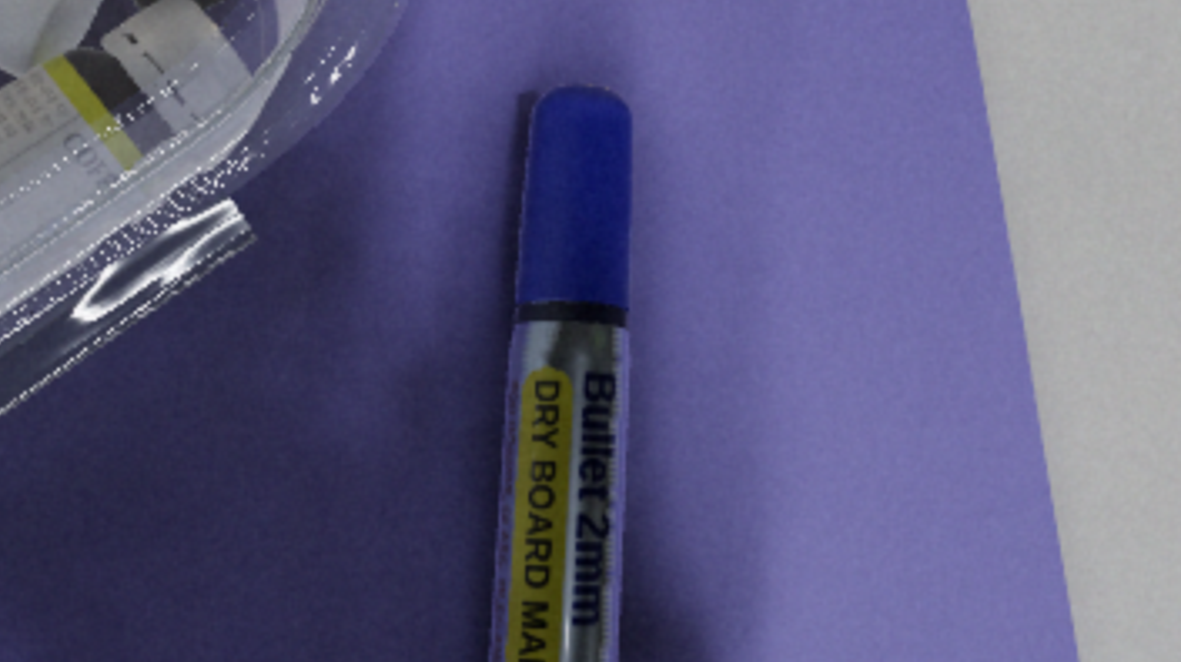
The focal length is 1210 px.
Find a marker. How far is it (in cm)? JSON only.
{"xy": [577, 479], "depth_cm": 17.5}
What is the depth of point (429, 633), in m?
0.185
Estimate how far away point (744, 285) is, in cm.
20.8
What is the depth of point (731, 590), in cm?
19.5
